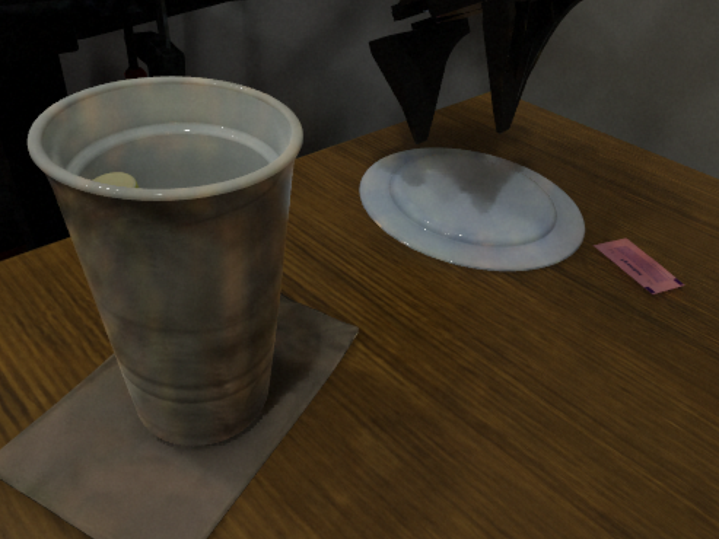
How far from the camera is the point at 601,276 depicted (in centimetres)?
40.6

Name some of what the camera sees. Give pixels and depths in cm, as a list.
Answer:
- cup (190, 251): 18.1 cm
- pink packet (623, 251): 42.9 cm
- white plate (468, 193): 45.8 cm

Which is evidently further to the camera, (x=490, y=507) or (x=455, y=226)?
(x=455, y=226)

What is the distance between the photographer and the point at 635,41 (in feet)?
1.914

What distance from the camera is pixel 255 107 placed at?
226mm

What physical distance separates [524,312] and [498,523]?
0.150 meters

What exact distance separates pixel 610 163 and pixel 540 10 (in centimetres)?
23.8

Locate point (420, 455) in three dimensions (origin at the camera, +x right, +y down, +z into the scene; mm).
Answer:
(30, 91, 274)

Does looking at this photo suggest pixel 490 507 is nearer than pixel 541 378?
Yes

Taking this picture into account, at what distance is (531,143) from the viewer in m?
0.575

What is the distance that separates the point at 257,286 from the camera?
8.33 inches

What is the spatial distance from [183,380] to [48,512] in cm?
8.1

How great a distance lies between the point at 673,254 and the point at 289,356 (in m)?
0.319

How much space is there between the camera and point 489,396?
30.7 centimetres

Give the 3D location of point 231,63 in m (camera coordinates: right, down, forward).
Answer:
(-0.254, -0.409, 1.106)

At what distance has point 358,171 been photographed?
1.610 feet

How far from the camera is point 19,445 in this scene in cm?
25.6

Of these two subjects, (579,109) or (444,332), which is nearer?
(444,332)
